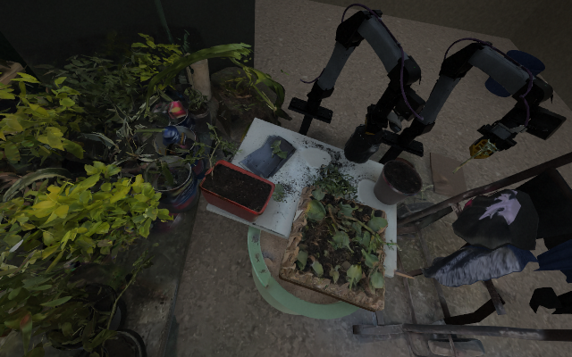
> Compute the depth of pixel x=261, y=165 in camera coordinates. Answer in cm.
about 91.4 centimetres
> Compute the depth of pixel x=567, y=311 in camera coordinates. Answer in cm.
about 63.5 centimetres
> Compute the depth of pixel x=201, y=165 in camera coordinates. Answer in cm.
about 111.1 centimetres
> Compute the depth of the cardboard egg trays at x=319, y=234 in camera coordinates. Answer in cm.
about 73.7 centimetres
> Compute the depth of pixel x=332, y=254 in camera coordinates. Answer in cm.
about 71.2 centimetres
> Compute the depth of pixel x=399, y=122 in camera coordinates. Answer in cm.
about 87.7 centimetres
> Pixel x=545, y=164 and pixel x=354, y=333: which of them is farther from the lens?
pixel x=354, y=333
